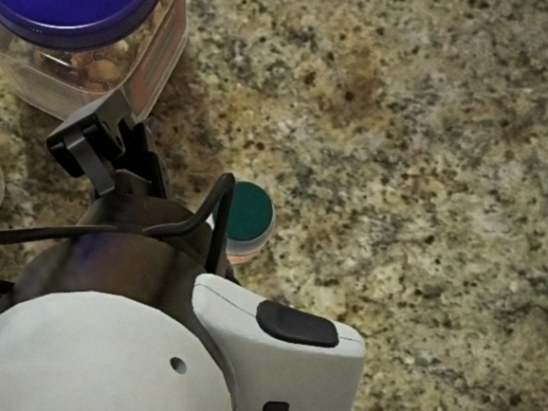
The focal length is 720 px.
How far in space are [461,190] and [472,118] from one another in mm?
65

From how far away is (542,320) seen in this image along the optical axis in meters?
0.596

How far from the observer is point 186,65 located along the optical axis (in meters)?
0.600

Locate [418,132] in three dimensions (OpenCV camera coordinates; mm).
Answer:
(122, -62, 613)

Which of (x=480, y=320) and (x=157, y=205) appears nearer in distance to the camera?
(x=157, y=205)

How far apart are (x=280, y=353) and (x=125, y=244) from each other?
2.50 inches

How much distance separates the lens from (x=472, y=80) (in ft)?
2.056

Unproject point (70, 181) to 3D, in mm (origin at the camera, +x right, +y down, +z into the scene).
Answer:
(-160, -19, 573)

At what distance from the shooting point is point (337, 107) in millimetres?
609

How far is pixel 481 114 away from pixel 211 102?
0.231 metres

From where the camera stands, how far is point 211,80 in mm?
601

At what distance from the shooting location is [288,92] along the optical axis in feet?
1.989

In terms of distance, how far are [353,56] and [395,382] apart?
0.273 metres

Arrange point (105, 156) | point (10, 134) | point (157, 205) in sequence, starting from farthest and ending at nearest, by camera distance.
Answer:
point (10, 134) → point (105, 156) → point (157, 205)

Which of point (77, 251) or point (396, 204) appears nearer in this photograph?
point (77, 251)

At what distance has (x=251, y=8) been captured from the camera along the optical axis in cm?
61.6

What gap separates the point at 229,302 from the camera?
0.805 feet

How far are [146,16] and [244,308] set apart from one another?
25.4cm

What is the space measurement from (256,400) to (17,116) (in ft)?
1.351

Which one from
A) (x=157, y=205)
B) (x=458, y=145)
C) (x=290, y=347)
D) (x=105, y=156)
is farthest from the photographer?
(x=458, y=145)

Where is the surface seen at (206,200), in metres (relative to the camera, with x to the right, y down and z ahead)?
(-0.025, -0.002, 0.264)

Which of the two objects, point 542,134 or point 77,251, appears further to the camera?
point 542,134

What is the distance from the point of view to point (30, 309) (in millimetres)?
208
